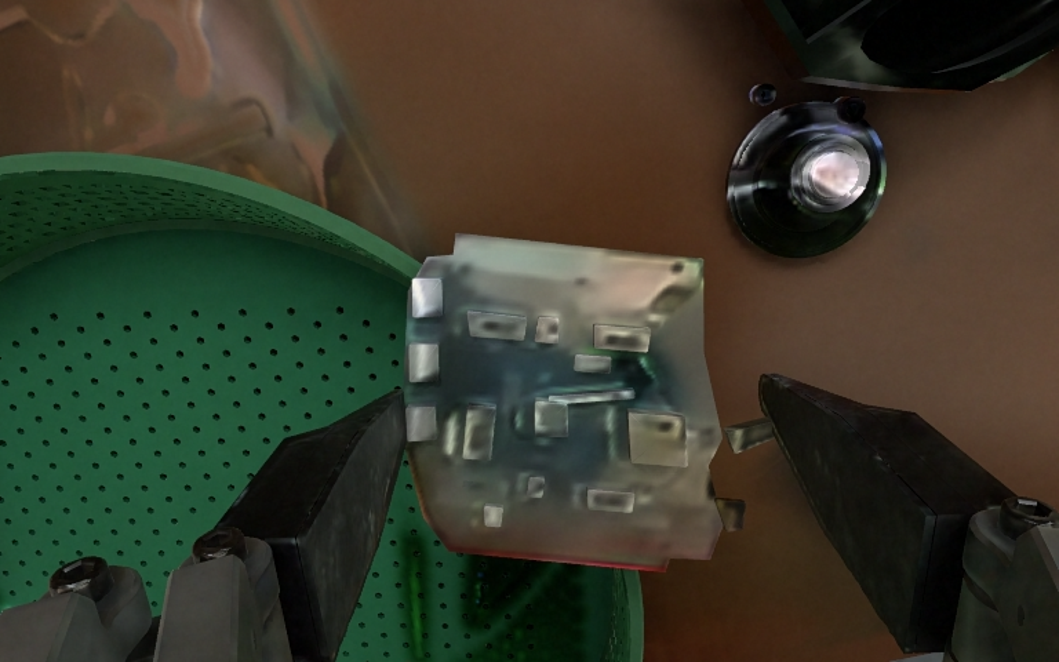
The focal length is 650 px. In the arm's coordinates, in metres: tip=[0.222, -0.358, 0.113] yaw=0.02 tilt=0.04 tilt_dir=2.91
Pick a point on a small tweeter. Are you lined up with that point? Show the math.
Small tweeter: at (828, 167)
Where the gripper would land: (577, 302)
Error right in the image ≈ 0.067 m
Error up in the image ≈ 0.039 m
Image right, in the arm's axes = (cos(yaw), sin(yaw)) = (cos(0.02), sin(0.02)) = (1.000, 0.020)
Image up, in the arm's axes = (-sin(yaw), cos(yaw)) = (-0.020, 1.000)
Move = error right × image right + error up × image up = 0.067 × (1.000, 0.020) + 0.039 × (-0.020, 1.000) = (0.066, 0.040) m
Goal = tip + move = (0.222, -0.358) + (0.066, 0.040) = (0.288, -0.318) m
Length of the move = √(0.066² + 0.040²) = 0.077 m
Lined up (within 0.02 m)? 0.077 ≥ 0.02, so no
